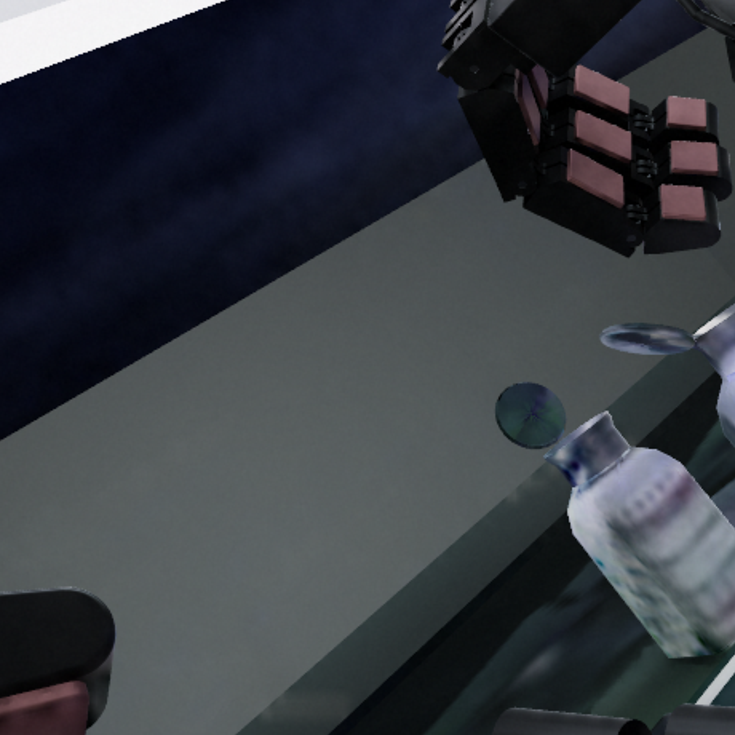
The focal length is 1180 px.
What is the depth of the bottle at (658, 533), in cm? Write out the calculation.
Physical span ≈ 6.4 cm
Opposite edges: (605, 575), (707, 496)
Span in the image = sqrt((707 - 605)^2 + (575 - 496)^2) = 129 px
Distance from the camera = focal length * physical span / span in the image = 1180 * 6.4 / 129 = 58.5 cm
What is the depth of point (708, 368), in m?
1.42
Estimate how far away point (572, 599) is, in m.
0.86
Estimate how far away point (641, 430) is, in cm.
133.3
